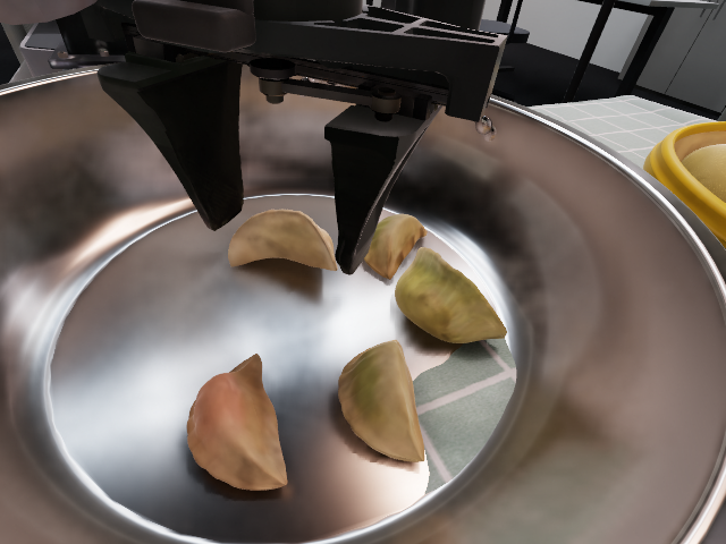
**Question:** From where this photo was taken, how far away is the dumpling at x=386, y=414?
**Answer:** 12.6 centimetres

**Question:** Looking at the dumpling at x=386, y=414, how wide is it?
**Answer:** 2.6 centimetres

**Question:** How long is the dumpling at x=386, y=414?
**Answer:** 3.6 centimetres

